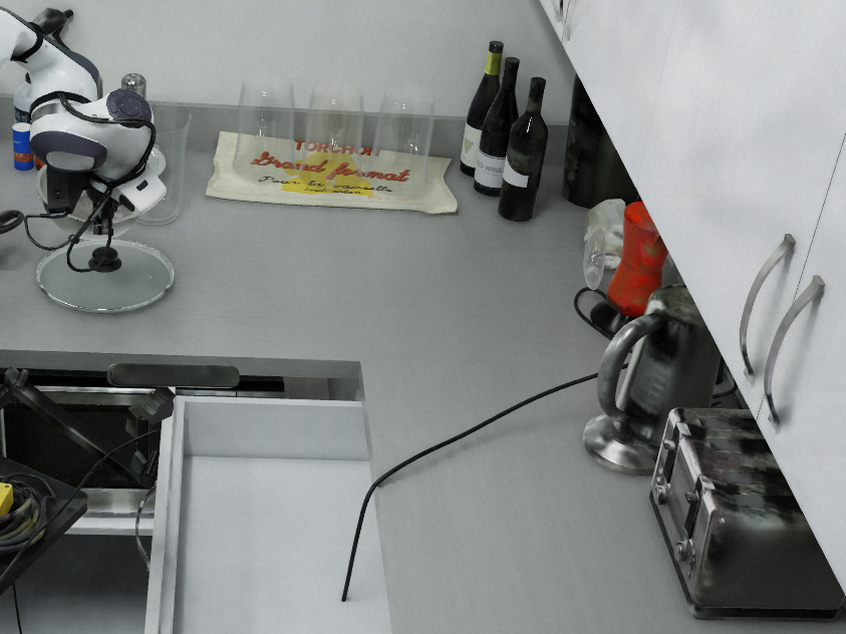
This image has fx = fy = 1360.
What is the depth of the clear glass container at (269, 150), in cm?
279.1
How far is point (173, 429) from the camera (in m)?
2.238
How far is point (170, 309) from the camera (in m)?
2.408
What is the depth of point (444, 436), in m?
2.163
